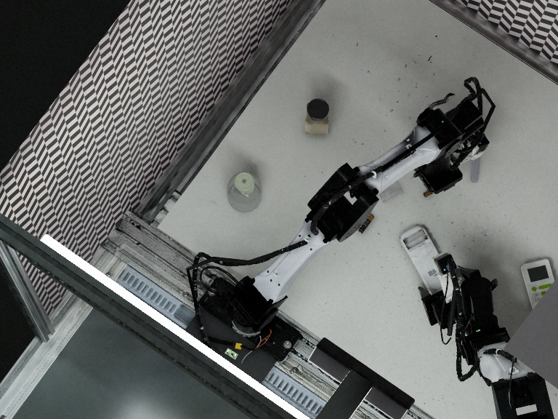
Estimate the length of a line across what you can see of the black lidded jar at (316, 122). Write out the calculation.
Actual span ≈ 4.5 cm
Edges: (305, 121), (328, 123)
Apparent span = sqrt((328 - 305)^2 + (123 - 121)^2) = 23 px
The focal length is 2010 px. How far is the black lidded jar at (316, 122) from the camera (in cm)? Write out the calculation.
Distance = focal length * actual span / apparent span = 2010 * 4.5 / 23 = 393.3 cm
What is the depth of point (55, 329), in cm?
388.0
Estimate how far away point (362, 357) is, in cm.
387.1
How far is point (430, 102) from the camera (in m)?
4.003
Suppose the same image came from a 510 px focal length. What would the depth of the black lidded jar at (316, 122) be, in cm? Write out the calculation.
Distance = focal length * actual span / apparent span = 510 * 4.5 / 23 = 99.8 cm
